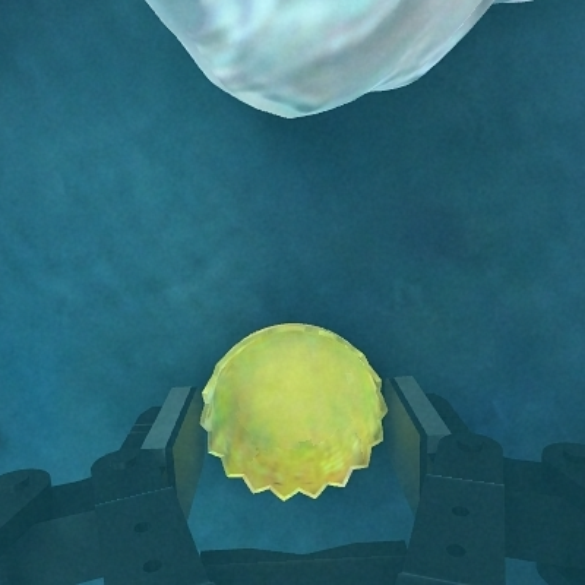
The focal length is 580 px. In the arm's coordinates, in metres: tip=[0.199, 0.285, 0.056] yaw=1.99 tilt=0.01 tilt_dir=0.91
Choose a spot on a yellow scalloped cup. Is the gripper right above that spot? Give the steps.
Yellow scalloped cup: pixel (272, 436)
Where the gripper would land: (292, 395)
Offset right in the picture ≈ -0.007 m
Offset up in the picture ≈ -0.010 m
Picture right, in the arm's axes = (cos(yaw), sin(yaw)) = (cos(1.99), sin(1.99)) = (-0.407, 0.913)
Picture up, in the arm's axes = (-sin(yaw), cos(yaw)) = (-0.913, -0.407)
Move = offset right × picture right + offset up × picture up = -0.007 × (-0.407, 0.913) + (-0.010) × (-0.913, -0.407) = (0.012, -0.002) m
Target = tip + move = (0.199, 0.285) + (0.012, -0.002) = (0.211, 0.283) m
Distance to move = √(0.012² + (-0.002)²) = 0.012 m
Lined up (within 0.02 m)? 0.012 < 0.02, so yes
